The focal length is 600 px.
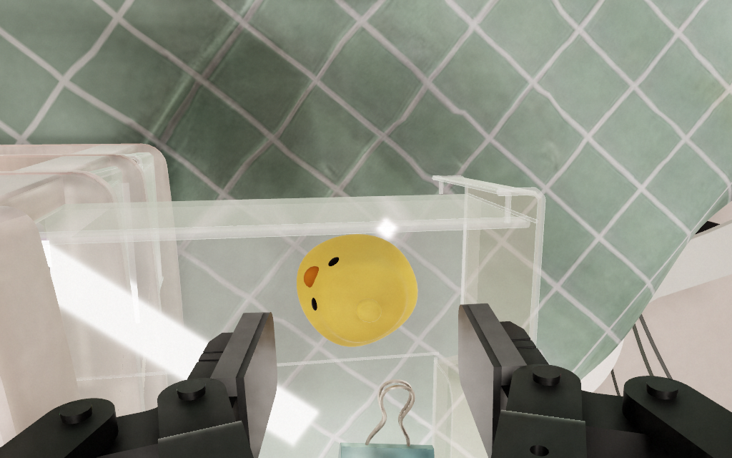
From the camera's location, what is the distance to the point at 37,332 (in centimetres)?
13.2

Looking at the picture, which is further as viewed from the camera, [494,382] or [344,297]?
[344,297]

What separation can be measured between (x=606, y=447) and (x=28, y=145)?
29.6cm

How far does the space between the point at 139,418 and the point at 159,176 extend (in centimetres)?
22.0

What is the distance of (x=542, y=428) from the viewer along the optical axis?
0.282 ft

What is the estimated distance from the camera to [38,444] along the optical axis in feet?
0.312

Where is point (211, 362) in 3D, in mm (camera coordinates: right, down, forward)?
(-34, 29, 132)

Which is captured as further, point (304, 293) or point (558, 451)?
point (304, 293)

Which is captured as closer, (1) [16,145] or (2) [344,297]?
(2) [344,297]

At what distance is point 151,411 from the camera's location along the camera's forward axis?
0.113m

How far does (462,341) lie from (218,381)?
0.207ft

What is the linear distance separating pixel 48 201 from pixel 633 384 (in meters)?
0.158

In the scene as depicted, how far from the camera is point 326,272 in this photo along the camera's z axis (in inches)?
7.27

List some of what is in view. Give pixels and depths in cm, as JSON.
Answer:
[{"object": "yellow round toy", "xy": [334, 291], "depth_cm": 18.0}]

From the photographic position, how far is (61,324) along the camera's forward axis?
0.465ft

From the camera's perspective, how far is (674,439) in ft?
0.306

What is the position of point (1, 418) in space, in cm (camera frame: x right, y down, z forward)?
(-7.2, 3.7, 11.9)

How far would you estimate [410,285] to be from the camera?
19.3 cm
